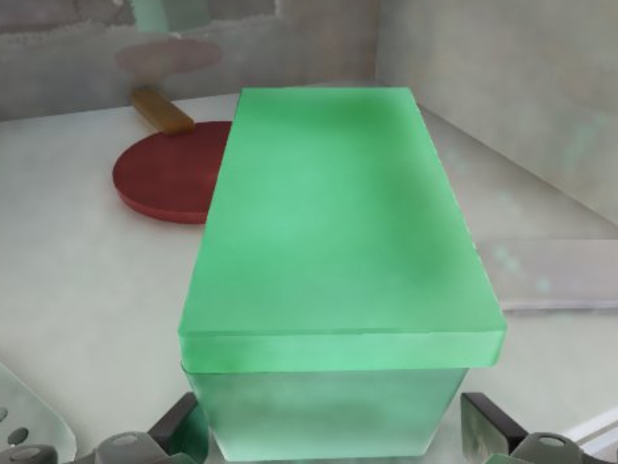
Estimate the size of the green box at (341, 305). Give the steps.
True size ≈ 15.2 cm
Edges: (340, 88), (343, 457)
Size in the image = √((343 − 340)² + (457 − 88)²) = 369 px
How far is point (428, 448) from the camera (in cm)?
15.9
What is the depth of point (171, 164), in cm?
32.0
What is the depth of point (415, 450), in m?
0.15
